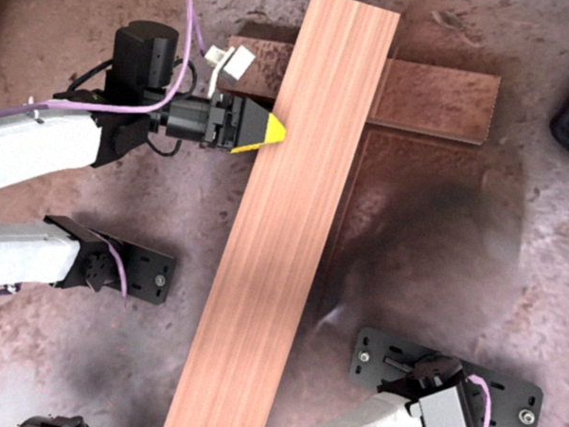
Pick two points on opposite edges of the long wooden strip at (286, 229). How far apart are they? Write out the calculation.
Physical span: about 11.4 cm
Endpoints: (236, 212), (325, 242)
Apparent span = sqrt((325 - 236)^2 + (242 - 212)^2) = 94 px
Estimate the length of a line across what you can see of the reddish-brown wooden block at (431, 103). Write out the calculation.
Physical span: about 8.7 cm
Endpoints: (426, 134), (439, 66)
Apparent span = sqrt((439 - 426)^2 + (134 - 66)^2) = 69 px
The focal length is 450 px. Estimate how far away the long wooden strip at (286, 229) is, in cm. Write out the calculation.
Distance from the camera = focal length * physical span / apparent span = 450 * 11.4 / 94 = 54.6 cm
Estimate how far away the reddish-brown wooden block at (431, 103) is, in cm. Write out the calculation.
Distance from the camera = focal length * physical span / apparent span = 450 * 8.7 / 69 = 56.7 cm
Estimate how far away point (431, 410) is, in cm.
39.8
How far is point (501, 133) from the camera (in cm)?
57.1
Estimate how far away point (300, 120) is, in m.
0.565
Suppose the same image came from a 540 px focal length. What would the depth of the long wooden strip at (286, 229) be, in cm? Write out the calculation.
Distance from the camera = focal length * physical span / apparent span = 540 * 11.4 / 94 = 65.5 cm
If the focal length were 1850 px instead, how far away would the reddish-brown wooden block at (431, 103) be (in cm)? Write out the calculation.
Distance from the camera = focal length * physical span / apparent span = 1850 * 8.7 / 69 = 233.3 cm
